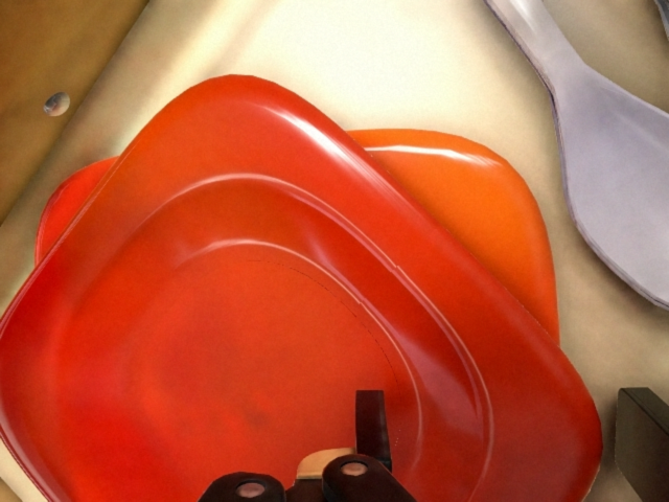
**Is the spot at (537, 287) at a shallower depth than the spot at (283, 358)?**
yes

**Am I right that the spot at (162, 449) is closer to the camera than the spot at (454, 501), or not?**
no

**Depth ordering question: the spot at (561, 208) in front of the spot at (25, 264) relative to the camera?**
yes

**Quick one: depth of the spot at (229, 117)? Use a full sentence.**
From where the picture was taken, the spot at (229, 117) is about 0.161 metres away.

